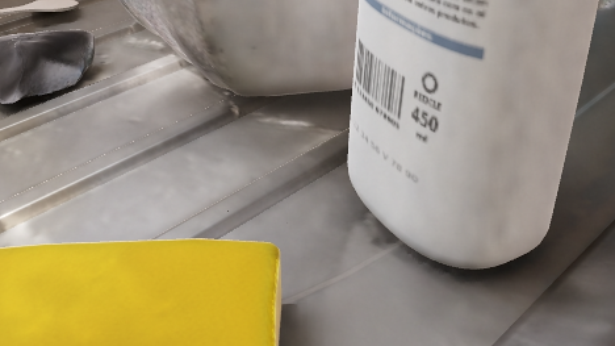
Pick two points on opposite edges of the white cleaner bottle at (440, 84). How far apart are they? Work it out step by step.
Actual size ≈ 6.1 cm
Endpoints: (353, 77), (578, 96)
Size in the image = √((578 - 353)² + (96 - 77)²) = 226 px
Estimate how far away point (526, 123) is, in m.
0.151
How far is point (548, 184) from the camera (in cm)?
16.8
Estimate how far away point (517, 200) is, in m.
0.165
